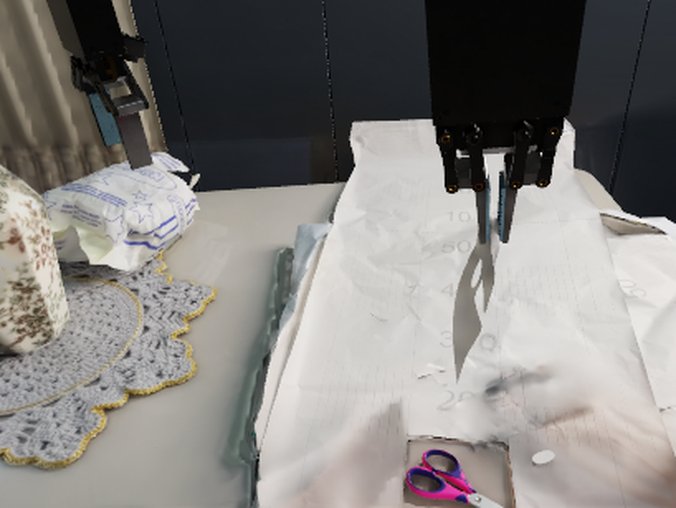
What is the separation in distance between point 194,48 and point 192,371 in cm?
147.0

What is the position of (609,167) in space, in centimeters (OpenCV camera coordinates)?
(97.2, -30.5, 212.1)

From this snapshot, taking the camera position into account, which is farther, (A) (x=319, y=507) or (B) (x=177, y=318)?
(B) (x=177, y=318)

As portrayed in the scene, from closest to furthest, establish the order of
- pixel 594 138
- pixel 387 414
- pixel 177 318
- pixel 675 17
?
pixel 387 414
pixel 177 318
pixel 675 17
pixel 594 138

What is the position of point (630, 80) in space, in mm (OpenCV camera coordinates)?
(962, -567, 1962)

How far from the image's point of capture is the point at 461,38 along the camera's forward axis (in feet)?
1.23

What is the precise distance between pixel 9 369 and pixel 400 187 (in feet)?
2.19

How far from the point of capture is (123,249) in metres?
0.88

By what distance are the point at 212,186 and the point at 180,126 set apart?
0.747 ft

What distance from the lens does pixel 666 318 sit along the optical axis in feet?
2.34

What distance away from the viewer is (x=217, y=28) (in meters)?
1.90

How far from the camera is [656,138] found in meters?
2.06

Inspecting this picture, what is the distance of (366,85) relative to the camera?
1979mm

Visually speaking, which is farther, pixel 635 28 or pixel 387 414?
pixel 635 28

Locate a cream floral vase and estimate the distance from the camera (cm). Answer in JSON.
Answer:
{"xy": [12, 237], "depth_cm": 67.8}

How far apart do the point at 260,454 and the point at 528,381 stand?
0.30 metres

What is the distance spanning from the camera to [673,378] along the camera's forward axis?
0.63m

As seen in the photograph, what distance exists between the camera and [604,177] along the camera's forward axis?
2140 millimetres
